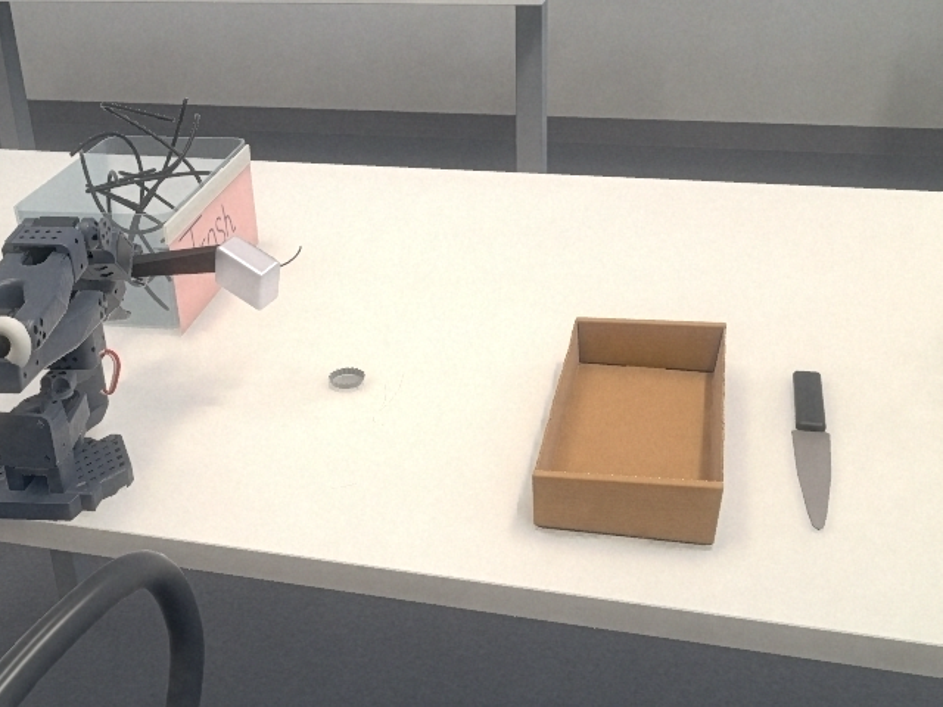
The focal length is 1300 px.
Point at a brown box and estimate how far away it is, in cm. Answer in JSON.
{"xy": [619, 376], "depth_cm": 107.1}
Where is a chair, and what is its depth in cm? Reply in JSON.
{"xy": [81, 606], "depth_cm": 76.8}
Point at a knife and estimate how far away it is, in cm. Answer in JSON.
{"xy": [812, 439], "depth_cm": 96.9}
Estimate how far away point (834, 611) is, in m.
0.79
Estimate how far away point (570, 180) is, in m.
1.52
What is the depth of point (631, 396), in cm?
104.0
